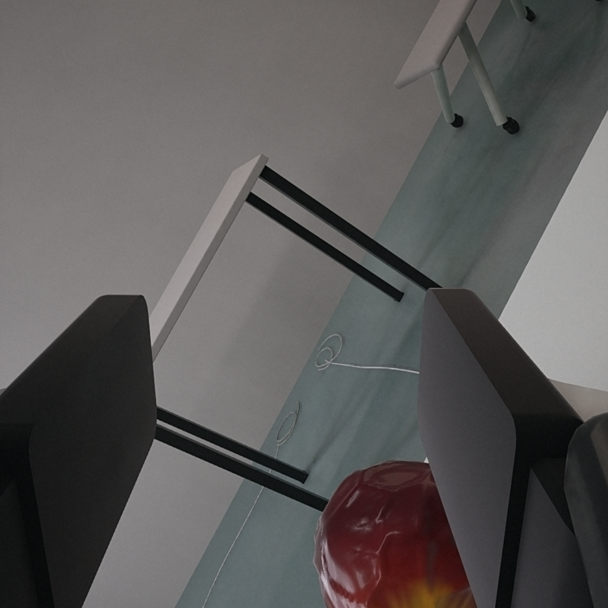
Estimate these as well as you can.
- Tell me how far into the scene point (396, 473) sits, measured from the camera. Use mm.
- It's 240 mm away.
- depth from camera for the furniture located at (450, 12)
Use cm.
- Maybe 178.1 cm.
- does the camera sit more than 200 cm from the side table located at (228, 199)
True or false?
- False
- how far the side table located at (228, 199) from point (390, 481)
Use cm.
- They're about 156.5 cm apart.
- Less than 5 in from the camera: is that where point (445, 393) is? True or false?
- True
